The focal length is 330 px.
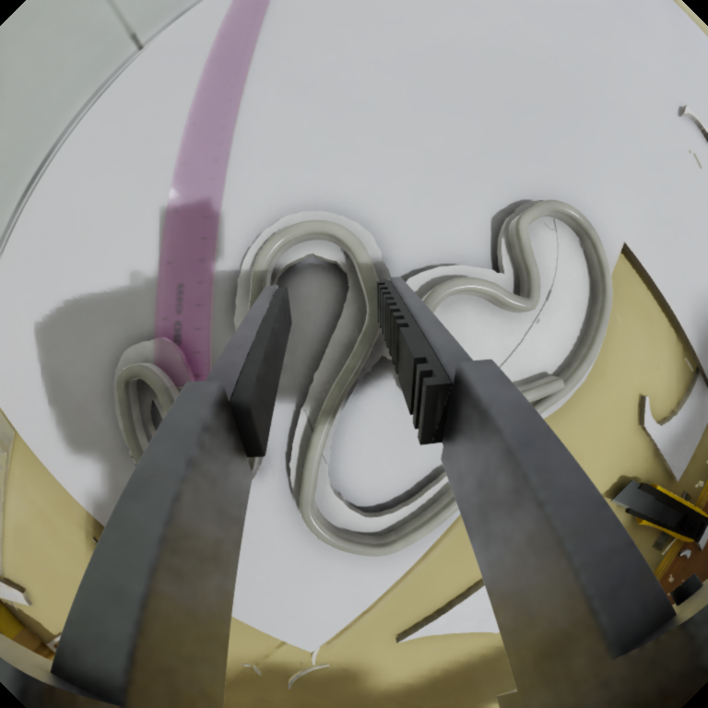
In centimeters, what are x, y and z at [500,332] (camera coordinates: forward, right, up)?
(13.5, 6.3, 0.9)

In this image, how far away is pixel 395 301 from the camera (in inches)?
3.02

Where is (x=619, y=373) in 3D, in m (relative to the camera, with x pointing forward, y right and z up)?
(0.153, 0.157, -0.012)

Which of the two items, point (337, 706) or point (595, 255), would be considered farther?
point (337, 706)

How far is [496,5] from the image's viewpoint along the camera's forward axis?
13.8cm

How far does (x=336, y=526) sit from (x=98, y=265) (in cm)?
17.5

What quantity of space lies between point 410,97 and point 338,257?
103mm

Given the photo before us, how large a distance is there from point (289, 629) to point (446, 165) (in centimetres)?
26.3

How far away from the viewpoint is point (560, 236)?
13.5 cm

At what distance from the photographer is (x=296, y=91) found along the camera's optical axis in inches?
5.32

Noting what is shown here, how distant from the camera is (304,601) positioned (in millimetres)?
143

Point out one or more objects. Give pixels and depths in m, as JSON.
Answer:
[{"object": "yellow utility knife", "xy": [673, 519], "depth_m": 0.148}, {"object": "pink plastic ruler", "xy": [174, 359], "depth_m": 0.130}, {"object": "white foam triangular scrap", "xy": [465, 615], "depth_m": 0.147}]

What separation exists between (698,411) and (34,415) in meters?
0.457

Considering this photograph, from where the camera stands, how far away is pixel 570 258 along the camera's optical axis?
0.135m

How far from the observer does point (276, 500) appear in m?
0.140

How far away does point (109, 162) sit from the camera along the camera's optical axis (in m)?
0.131

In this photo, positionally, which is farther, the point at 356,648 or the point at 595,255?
the point at 356,648
